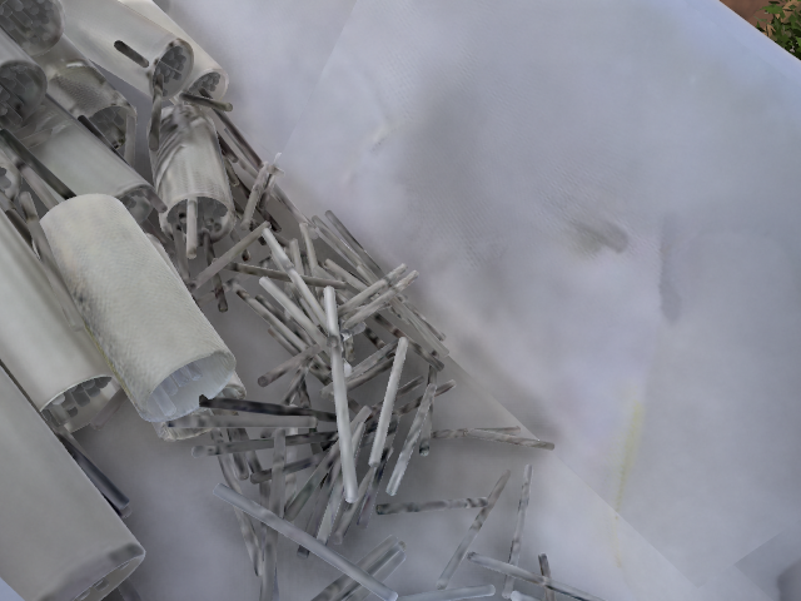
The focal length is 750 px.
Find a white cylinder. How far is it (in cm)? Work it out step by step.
Position in the image: (159, 327)
Endpoints: (64, 201), (198, 403)
Span in the image = √((198 − 64)² + (403 − 201)²) = 242 px
Physical span ≈ 4.9 cm
Depth = focal length × physical span / span in the image = 750 × 4.9 / 242 = 15.2 cm
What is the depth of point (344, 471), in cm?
14.6
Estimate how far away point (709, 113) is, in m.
0.19
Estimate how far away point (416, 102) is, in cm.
22.2
